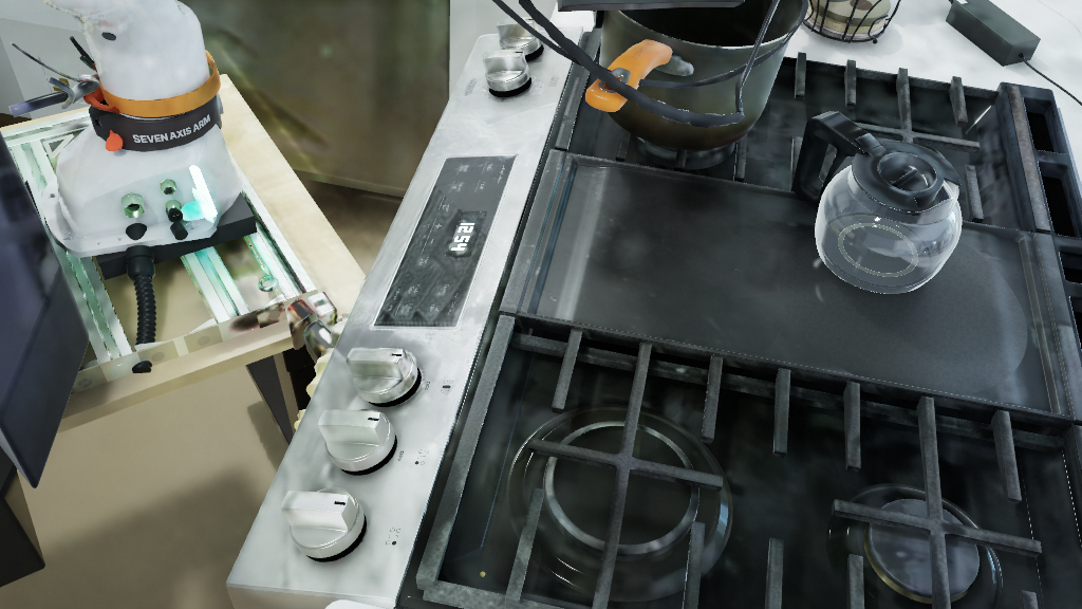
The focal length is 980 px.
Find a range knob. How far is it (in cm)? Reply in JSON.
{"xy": [356, 440], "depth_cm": 75.1}
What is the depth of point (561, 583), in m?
0.725
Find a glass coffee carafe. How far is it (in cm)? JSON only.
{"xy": [864, 195], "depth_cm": 83.4}
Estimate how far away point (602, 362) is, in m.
0.835
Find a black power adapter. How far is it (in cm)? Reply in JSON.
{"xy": [993, 39], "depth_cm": 120.5}
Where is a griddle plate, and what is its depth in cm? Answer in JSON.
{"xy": [758, 258], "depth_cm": 90.6}
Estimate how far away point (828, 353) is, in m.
0.831
